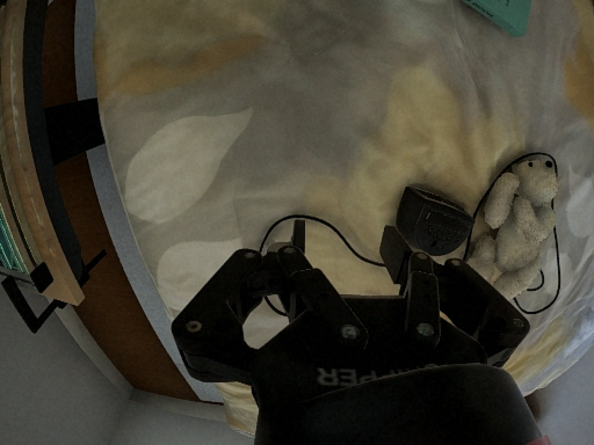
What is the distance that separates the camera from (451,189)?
269mm

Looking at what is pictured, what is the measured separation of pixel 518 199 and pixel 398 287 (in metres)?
0.194

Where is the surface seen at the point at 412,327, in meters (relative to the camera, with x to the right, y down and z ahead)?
(0.037, 0.034, 0.073)

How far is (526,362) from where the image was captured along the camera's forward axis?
1.569 ft

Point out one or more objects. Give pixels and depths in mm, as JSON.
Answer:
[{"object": "black alarm clock", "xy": [432, 220], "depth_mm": 247}, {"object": "white plush bear", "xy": [534, 189], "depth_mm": 214}]

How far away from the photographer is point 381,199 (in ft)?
0.860

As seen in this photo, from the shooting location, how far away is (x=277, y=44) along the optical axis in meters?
0.195

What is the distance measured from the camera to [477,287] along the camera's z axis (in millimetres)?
96

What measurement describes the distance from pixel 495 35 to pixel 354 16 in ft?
0.569

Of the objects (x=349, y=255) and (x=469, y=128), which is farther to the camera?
(x=349, y=255)

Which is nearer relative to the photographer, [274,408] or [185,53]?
[274,408]

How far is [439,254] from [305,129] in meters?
0.205

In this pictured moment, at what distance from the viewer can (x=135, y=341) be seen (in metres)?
1.447

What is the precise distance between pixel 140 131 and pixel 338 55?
0.213 metres

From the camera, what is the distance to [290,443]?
0.116ft

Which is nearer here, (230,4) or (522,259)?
(230,4)

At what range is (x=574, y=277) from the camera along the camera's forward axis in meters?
0.326

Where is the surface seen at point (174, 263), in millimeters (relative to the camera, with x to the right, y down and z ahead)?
(-159, 53, 308)
